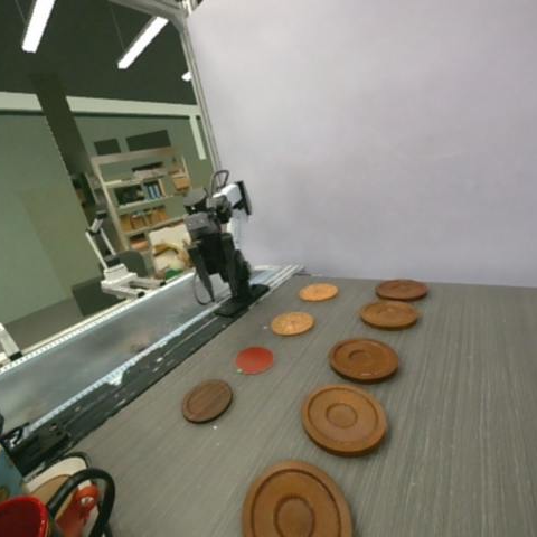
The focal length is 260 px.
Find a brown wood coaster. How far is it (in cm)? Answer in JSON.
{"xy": [402, 311], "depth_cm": 55.1}
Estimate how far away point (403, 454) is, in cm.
30.3
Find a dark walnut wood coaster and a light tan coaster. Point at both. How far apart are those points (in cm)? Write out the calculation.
Dark walnut wood coaster: at (218, 396), depth ≈ 44.9 cm
Light tan coaster: at (302, 326), depth ≈ 59.1 cm
Difference in the image plane ≈ 20.2 cm
Depth difference = 59.1 - 44.9 = 14.2 cm
Straight-line distance = √(difference in the image plane² + depth difference²) = √(20.2² + 14.2²) = 24.7 cm
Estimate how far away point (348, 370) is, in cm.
42.9
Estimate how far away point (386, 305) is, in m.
0.585
